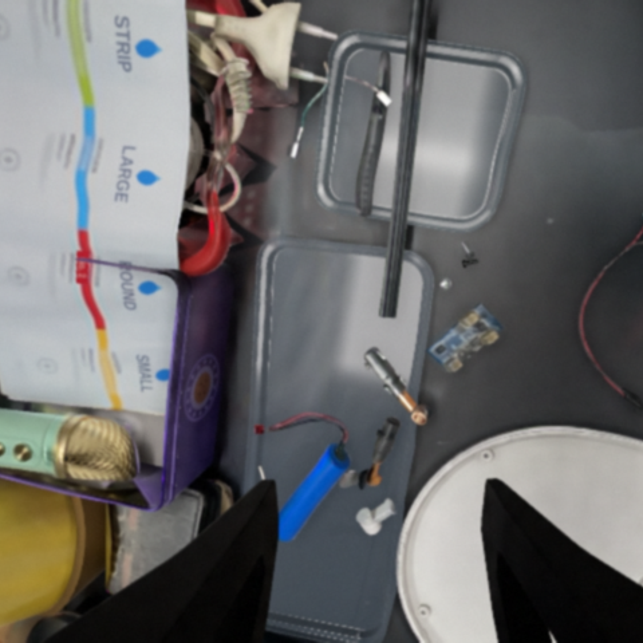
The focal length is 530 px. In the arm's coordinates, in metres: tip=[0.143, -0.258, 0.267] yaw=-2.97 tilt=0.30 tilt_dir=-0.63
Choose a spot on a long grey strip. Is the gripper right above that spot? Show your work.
Long grey strip: at (365, 210)
Where the gripper would land: (447, 328)
Error right in the picture ≈ -0.043 m
Error up in the picture ≈ 0.063 m
Picture right, in the arm's axes = (cos(yaw), sin(yaw)) = (cos(-2.97), sin(-2.97)) = (-0.985, -0.171)
Picture up, in the arm's axes = (-sin(yaw), cos(yaw)) = (0.171, -0.985)
Move = error right × picture right + error up × picture up = -0.043 × (-0.985, -0.171) + 0.063 × (0.171, -0.985) = (0.053, -0.055) m
Target = tip + move = (0.143, -0.258) + (0.053, -0.055) = (0.196, -0.313) m
Length of the move = √(0.053² + (-0.055)²) = 0.076 m
Lined up (within 0.02 m)? 0.076 ≥ 0.02, so no
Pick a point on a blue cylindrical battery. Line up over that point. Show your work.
Blue cylindrical battery: at (312, 485)
Where the gripper would land: (447, 328)
Error right in the picture ≈ -0.073 m
Error up in the picture ≈ -0.092 m
Picture right, in the arm's axes = (cos(yaw), sin(yaw)) = (cos(-2.97), sin(-2.97)) = (-0.985, -0.171)
Picture up, in the arm's axes = (-sin(yaw), cos(yaw)) = (0.171, -0.985)
Move = error right × picture right + error up × picture up = -0.073 × (-0.985, -0.171) + (-0.092) × (0.171, -0.985) = (0.056, 0.103) m
Target = tip + move = (0.143, -0.258) + (0.056, 0.103) = (0.199, -0.155) m
Length of the move = √(0.056² + 0.103²) = 0.117 m
Lined up to begin with (within 0.02 m)? 0.117 ≥ 0.02, so no
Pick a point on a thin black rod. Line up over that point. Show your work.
Thin black rod: at (418, 18)
Where the gripper would land: (447, 328)
Error right in the picture ≈ -0.018 m
Error up in the picture ≈ 0.154 m
Picture right, in the arm's axes = (cos(yaw), sin(yaw)) = (cos(-2.97), sin(-2.97)) = (-0.985, -0.171)
Picture up, in the arm's axes = (-sin(yaw), cos(yaw)) = (0.171, -0.985)
Move = error right × picture right + error up × picture up = -0.018 × (-0.985, -0.171) + 0.154 × (0.171, -0.985) = (0.044, -0.149) m
Target = tip + move = (0.143, -0.258) + (0.044, -0.149) = (0.187, -0.407) m
Length of the move = √(0.044² + (-0.149)²) = 0.155 m
Lined up to begin with (within 0.02 m)? 0.155 ≥ 0.02, so no
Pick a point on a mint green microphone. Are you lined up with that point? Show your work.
Mint green microphone: at (81, 440)
Where the gripper would land: (447, 328)
Error right in the picture ≈ -0.191 m
Error up in the picture ≈ -0.060 m
Picture right, in the arm's axes = (cos(yaw), sin(yaw)) = (cos(-2.97), sin(-2.97)) = (-0.985, -0.171)
Picture up, in the arm's axes = (-sin(yaw), cos(yaw)) = (0.171, -0.985)
Move = error right × picture right + error up × picture up = -0.191 × (-0.985, -0.171) + (-0.060) × (0.171, -0.985) = (0.178, 0.092) m
Target = tip + move = (0.143, -0.258) + (0.178, 0.092) = (0.321, -0.166) m
Length of the move = √(0.178² + 0.092²) = 0.200 m
Lined up (within 0.02 m)? 0.200 ≥ 0.02, so no
